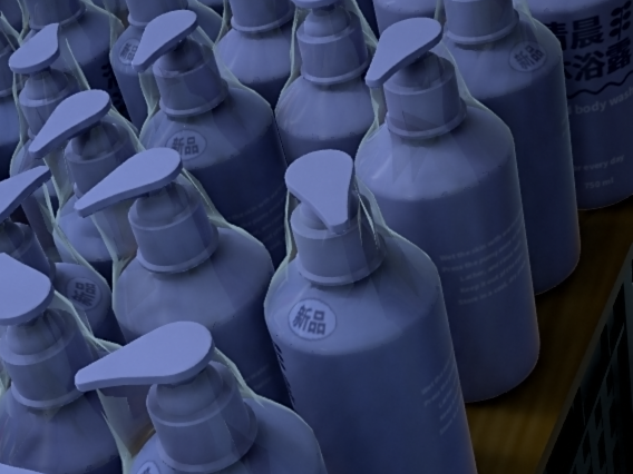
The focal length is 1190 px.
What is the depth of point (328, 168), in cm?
49.9
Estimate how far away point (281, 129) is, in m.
0.671
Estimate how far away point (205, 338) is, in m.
0.436
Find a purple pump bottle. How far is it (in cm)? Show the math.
Position in the image: (327, 324)
Opposite edges: (284, 379), (448, 327)
Apparent span = √((448 − 284)² + (379 − 327)²) = 172 px
Real span ≈ 7.8 cm
Distance = focal length × real span ÷ apparent span = 1190 × 7.8 ÷ 172 = 54.0 cm
